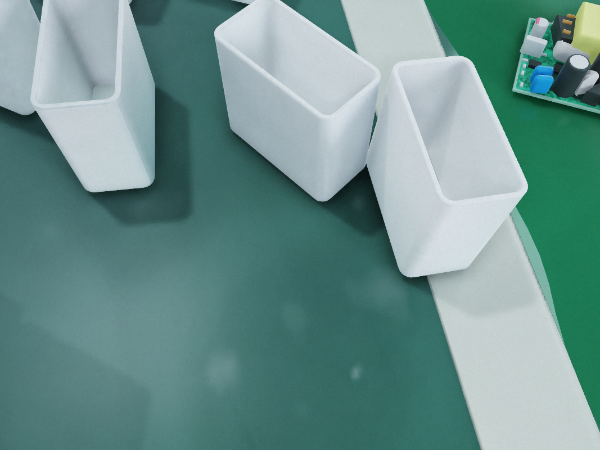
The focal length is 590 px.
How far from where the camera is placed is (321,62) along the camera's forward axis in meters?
0.224

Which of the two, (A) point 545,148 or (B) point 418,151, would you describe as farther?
(A) point 545,148

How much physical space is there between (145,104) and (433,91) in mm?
116

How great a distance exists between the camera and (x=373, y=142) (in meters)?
0.233

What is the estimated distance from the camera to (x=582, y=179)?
25.5 cm

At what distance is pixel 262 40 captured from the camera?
23.7 cm

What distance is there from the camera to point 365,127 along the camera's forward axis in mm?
220

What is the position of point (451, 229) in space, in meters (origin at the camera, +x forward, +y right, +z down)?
(0.192, 0.050, 0.002)

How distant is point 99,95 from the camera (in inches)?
10.53

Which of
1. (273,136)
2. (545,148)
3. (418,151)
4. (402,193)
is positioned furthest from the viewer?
(545,148)

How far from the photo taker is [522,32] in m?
0.296

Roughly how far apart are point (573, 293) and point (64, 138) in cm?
20.2

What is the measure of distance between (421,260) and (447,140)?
53 mm

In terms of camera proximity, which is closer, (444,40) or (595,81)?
(595,81)

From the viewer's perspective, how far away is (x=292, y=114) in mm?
207

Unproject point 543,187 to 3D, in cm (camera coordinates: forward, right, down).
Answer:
(25.3, 10.5, -1.6)

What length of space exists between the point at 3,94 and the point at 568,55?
0.256m
